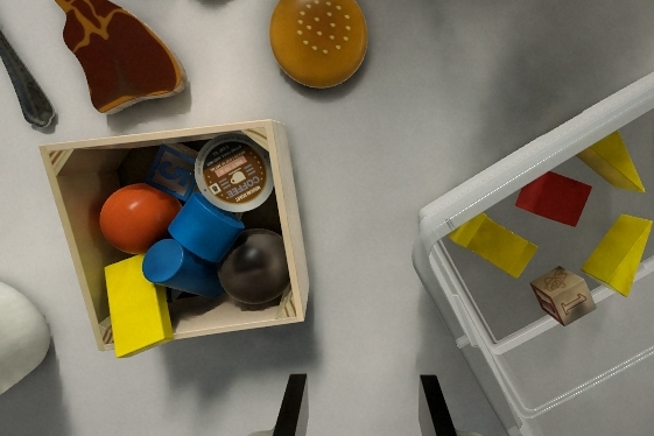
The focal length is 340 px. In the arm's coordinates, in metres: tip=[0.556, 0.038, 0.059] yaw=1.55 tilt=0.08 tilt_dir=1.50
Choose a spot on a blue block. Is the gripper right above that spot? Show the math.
Blue block: pixel (206, 226)
Spot straight below the gripper: (346, 268)
Offset right in the picture ~ -0.090 m
Offset up in the picture ~ 0.051 m
Picture right, in the arm's axes = (cos(yaw), sin(yaw)) = (cos(1.55), sin(1.55)) = (0.021, 1.000)
Picture up, in the arm's axes = (-sin(yaw), cos(yaw)) = (-1.000, 0.021)
Move = offset right * picture right + offset up * picture up = -0.090 * (0.021, 1.000) + 0.051 * (-1.000, 0.021) = (-0.053, -0.089) m
Goal = tip + move = (0.556, 0.038) + (-0.053, -0.089) = (0.503, -0.051) m
Length of the move = sqrt((-0.053)**2 + (-0.089)**2) = 0.104 m
Lined up (within 0.02 m)? 0.104 >= 0.02, so no
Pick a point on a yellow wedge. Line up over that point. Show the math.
Yellow wedge: pixel (620, 266)
Spot straight below the gripper: (346, 268)
Offset right in the picture ~ 0.216 m
Offset up in the picture ~ 0.006 m
Picture right, in the arm's axes = (cos(yaw), sin(yaw)) = (cos(1.55), sin(1.55)) = (0.021, 1.000)
Picture up, in the arm's axes = (-sin(yaw), cos(yaw)) = (-1.000, 0.021)
Move = offset right * picture right + offset up * picture up = 0.216 * (0.021, 1.000) + 0.006 * (-1.000, 0.021) = (-0.001, 0.216) m
Goal = tip + move = (0.556, 0.038) + (-0.001, 0.216) = (0.555, 0.254) m
Length of the move = sqrt((-0.001)**2 + 0.216**2) = 0.216 m
Already lined up (within 0.02 m)? 0.216 >= 0.02, so no
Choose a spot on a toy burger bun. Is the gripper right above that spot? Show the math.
Toy burger bun: pixel (309, 21)
Spot straight below the gripper: (346, 268)
Offset right in the picture ~ -0.025 m
Offset up in the picture ~ 0.186 m
Picture right, in the arm's axes = (cos(yaw), sin(yaw)) = (cos(1.55), sin(1.55)) = (0.021, 1.000)
Picture up, in the arm's axes = (-sin(yaw), cos(yaw)) = (-1.000, 0.021)
Move = offset right * picture right + offset up * picture up = -0.025 * (0.021, 1.000) + 0.186 * (-1.000, 0.021) = (-0.187, -0.021) m
Goal = tip + move = (0.556, 0.038) + (-0.187, -0.021) = (0.369, 0.017) m
Length of the move = sqrt((-0.187)**2 + (-0.021)**2) = 0.188 m
Lined up (within 0.02 m)? 0.188 >= 0.02, so no
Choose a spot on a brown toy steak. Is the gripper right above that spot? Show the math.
Brown toy steak: pixel (145, 72)
Spot straight below the gripper: (346, 268)
Offset right in the picture ~ -0.139 m
Offset up in the picture ~ 0.151 m
Picture right, in the arm's axes = (cos(yaw), sin(yaw)) = (cos(1.55), sin(1.55)) = (0.021, 1.000)
Picture up, in the arm's axes = (-sin(yaw), cos(yaw)) = (-1.000, 0.021)
Move = offset right * picture right + offset up * picture up = -0.139 * (0.021, 1.000) + 0.151 * (-1.000, 0.021) = (-0.154, -0.136) m
Goal = tip + move = (0.556, 0.038) + (-0.154, -0.136) = (0.402, -0.098) m
Length of the move = sqrt((-0.154)**2 + (-0.136)**2) = 0.205 m
Lined up (within 0.02 m)? 0.205 >= 0.02, so no
